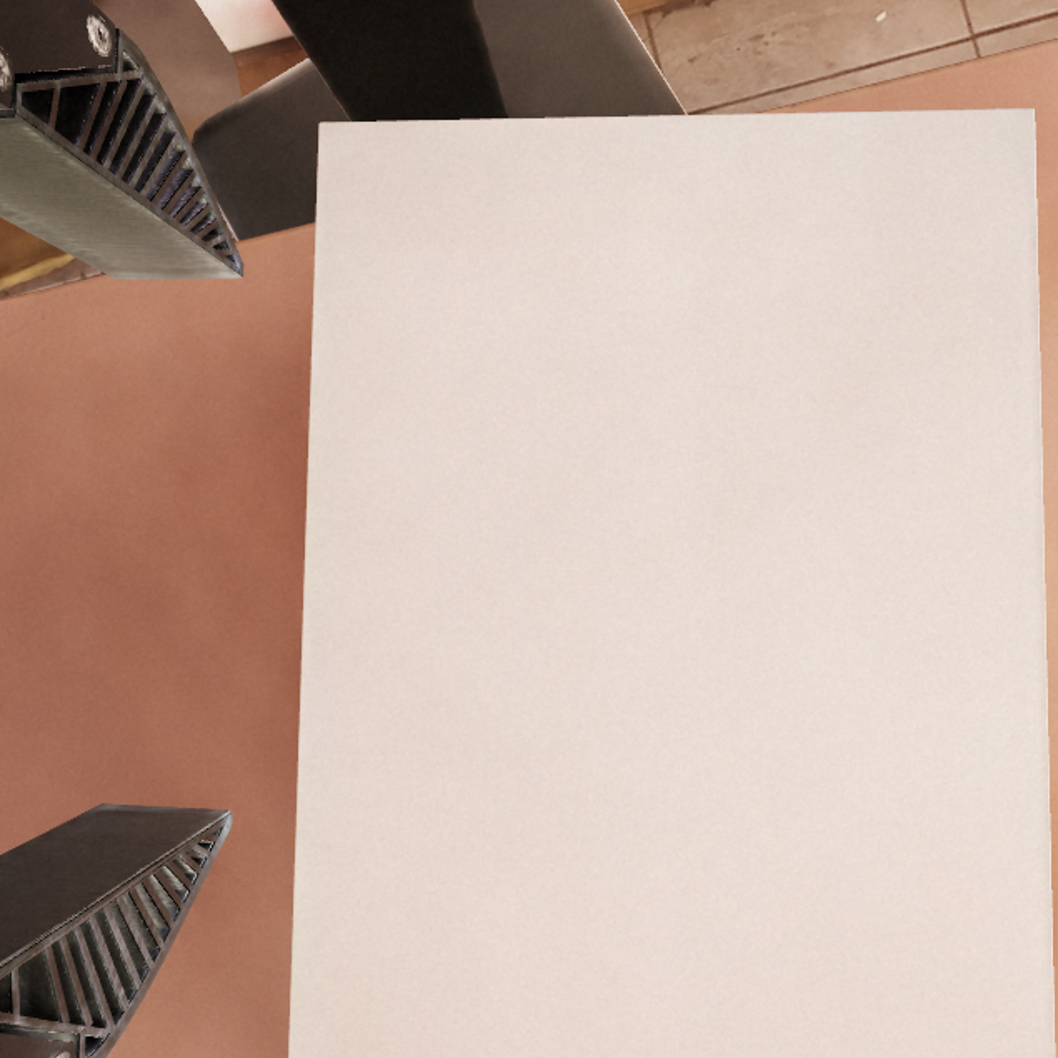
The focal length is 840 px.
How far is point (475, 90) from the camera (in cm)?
83.3
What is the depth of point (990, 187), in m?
0.168
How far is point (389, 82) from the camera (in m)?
0.752
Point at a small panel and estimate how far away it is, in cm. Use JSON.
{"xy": [805, 825], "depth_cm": 16.3}
